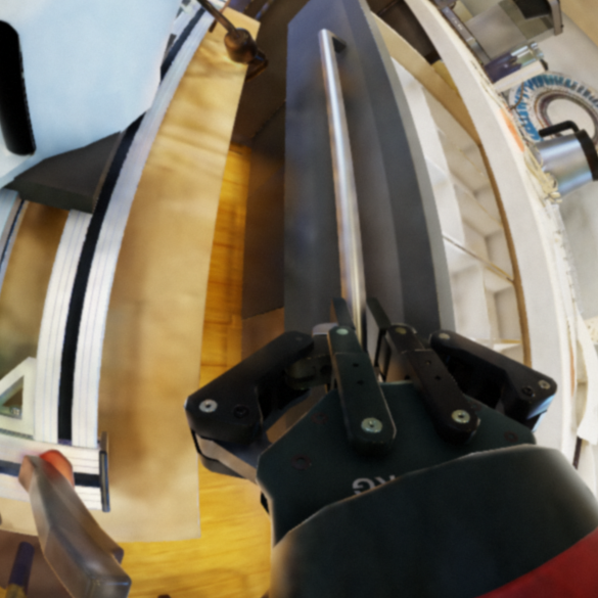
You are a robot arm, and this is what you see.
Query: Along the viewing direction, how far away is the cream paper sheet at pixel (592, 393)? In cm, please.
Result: ~38.5 centimetres
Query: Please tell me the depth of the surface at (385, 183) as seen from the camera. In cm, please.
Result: ~19.2 centimetres
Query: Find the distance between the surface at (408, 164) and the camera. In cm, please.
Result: ~17.7 centimetres
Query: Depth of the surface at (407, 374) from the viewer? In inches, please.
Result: ~4.0 inches
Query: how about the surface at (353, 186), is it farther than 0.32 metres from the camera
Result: No
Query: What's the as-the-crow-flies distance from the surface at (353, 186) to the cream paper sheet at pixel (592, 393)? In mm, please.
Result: ~622 millimetres
